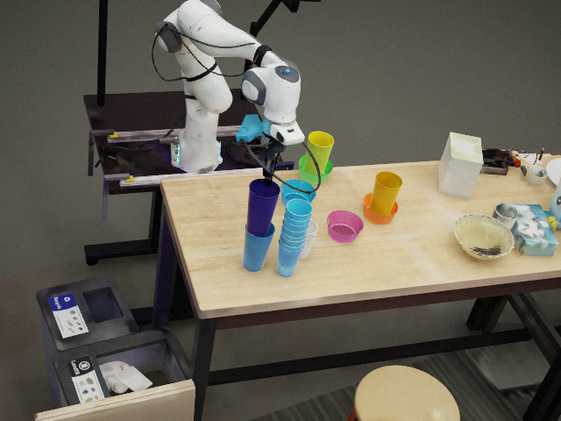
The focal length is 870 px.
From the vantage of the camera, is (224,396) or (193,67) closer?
(193,67)

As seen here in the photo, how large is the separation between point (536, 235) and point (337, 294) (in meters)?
0.72

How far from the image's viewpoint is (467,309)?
157.76 inches

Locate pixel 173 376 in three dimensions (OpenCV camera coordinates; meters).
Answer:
(-0.373, 0.577, 3.013)

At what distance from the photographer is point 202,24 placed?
7.958 feet

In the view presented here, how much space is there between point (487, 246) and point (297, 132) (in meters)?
0.89

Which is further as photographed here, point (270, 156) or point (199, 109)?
point (199, 109)

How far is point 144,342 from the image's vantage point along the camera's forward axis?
2920 millimetres

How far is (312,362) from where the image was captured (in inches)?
125.50

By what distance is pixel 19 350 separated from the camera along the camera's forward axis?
3425 mm

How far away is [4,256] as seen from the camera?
12.464ft

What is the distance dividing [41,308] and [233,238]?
761 millimetres

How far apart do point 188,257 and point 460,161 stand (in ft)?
3.29

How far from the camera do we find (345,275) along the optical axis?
8.701 ft

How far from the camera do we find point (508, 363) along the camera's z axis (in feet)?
12.42

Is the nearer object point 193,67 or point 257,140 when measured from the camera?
point 193,67

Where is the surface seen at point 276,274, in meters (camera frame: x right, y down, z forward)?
(-0.012, 0.191, 2.611)

